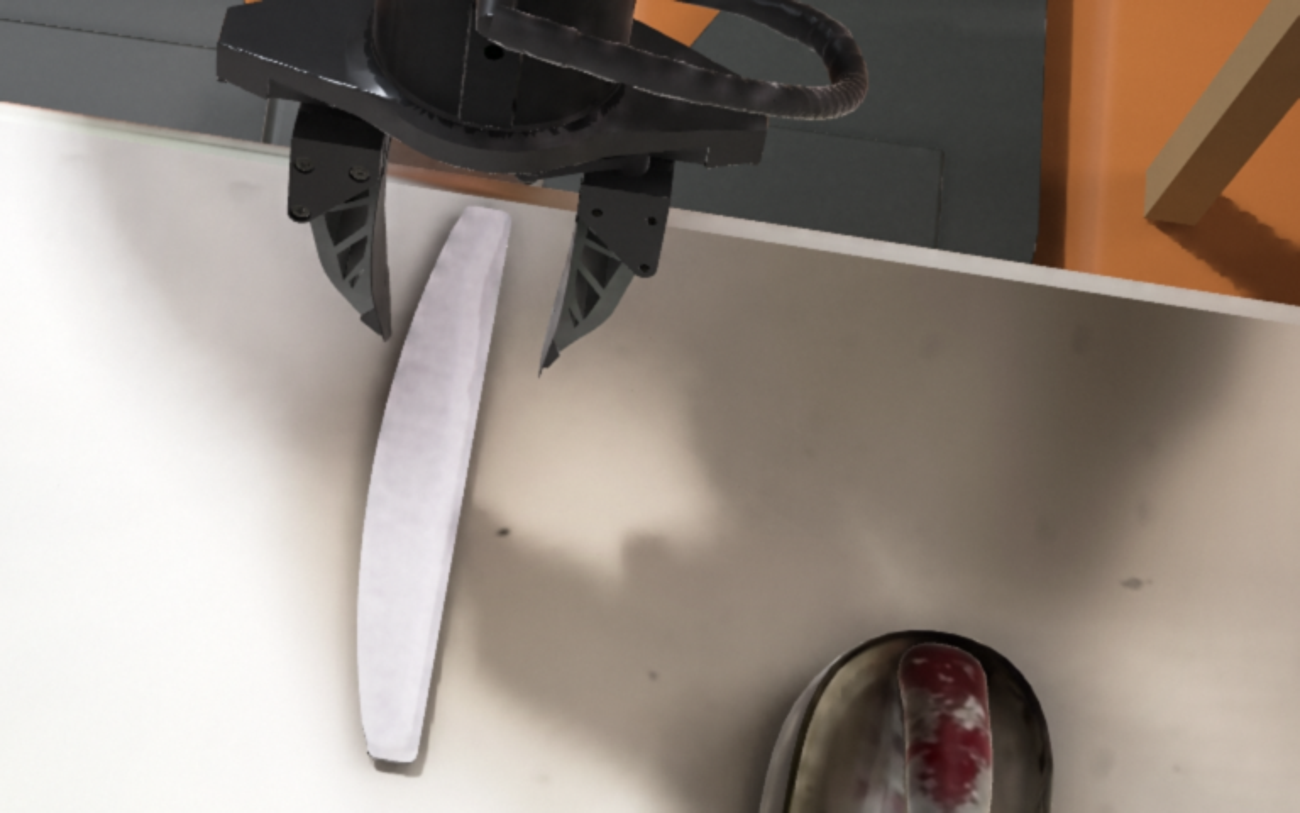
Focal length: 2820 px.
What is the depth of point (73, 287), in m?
0.899
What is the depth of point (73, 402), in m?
0.888
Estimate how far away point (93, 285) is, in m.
0.900
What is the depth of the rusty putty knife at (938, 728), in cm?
82.9
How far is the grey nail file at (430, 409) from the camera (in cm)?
91.5
